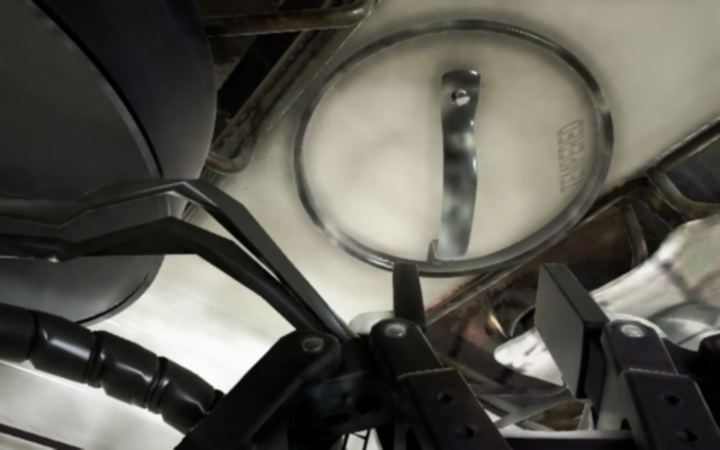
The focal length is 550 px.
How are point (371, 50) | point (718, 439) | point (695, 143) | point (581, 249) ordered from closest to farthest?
point (718, 439)
point (371, 50)
point (695, 143)
point (581, 249)

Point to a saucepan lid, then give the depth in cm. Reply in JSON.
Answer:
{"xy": [493, 181], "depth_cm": 28.3}

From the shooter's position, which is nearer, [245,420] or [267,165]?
[245,420]

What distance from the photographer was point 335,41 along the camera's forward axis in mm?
247

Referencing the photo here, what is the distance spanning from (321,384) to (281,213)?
0.219 meters

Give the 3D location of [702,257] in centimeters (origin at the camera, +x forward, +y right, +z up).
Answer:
(28.7, 17.8, -1.7)

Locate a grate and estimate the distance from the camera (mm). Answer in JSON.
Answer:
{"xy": [480, 290], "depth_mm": 360}

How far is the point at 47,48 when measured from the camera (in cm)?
21.7

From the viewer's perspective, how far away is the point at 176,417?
0.122m

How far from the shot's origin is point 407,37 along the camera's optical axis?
238mm

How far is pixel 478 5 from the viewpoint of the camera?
0.782 ft

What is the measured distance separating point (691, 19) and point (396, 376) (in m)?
0.226

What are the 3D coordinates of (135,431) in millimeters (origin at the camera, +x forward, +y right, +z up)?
(349, -142, -130)

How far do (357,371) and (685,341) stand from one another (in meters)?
0.302

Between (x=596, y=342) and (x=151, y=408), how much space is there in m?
0.102

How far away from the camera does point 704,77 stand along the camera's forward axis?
0.259m

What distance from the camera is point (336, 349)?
11.6 centimetres

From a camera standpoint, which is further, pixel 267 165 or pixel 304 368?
pixel 267 165

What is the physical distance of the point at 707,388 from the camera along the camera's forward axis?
114 mm
